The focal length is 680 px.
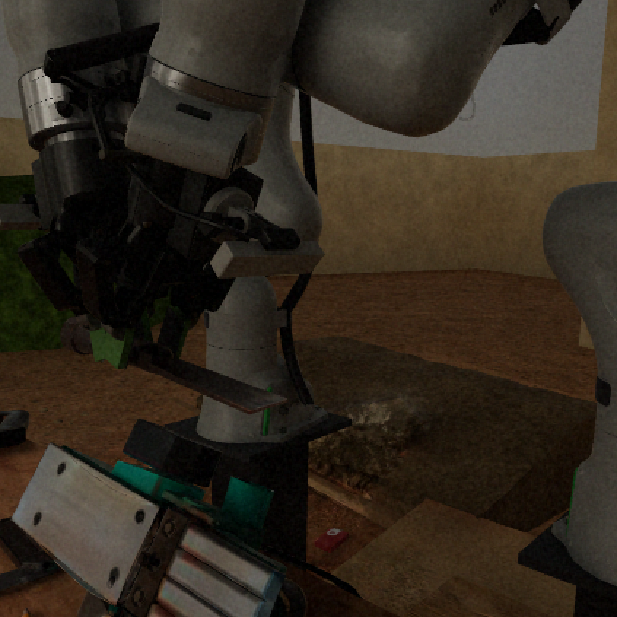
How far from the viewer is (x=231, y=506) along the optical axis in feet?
1.845

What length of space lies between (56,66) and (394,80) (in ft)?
0.797

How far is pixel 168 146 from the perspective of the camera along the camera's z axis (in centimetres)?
40.0

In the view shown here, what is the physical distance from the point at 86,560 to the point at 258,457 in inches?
17.43

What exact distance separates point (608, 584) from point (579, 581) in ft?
0.090

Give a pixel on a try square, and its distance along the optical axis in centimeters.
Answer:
(35,563), 67.0 centimeters

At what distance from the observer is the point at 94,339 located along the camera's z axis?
1.848ft

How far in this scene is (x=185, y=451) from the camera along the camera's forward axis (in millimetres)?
573

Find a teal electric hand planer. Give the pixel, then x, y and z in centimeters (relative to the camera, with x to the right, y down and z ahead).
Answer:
(202, 575), at (-7.6, 19.0, 48.6)

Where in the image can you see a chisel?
(254,400)

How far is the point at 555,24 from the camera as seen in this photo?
48.3 cm

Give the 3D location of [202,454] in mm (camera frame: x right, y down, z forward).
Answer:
(-90, 123, 578)

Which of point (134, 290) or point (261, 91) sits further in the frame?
point (134, 290)

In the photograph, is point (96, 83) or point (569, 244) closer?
point (96, 83)

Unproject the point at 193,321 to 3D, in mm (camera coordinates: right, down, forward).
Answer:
(-94, 11, 564)

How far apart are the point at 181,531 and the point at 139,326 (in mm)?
172

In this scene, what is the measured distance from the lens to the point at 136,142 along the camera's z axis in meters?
0.402

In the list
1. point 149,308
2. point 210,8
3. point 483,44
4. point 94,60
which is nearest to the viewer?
point 210,8

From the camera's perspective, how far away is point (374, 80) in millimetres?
429

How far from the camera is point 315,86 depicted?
47.9 cm
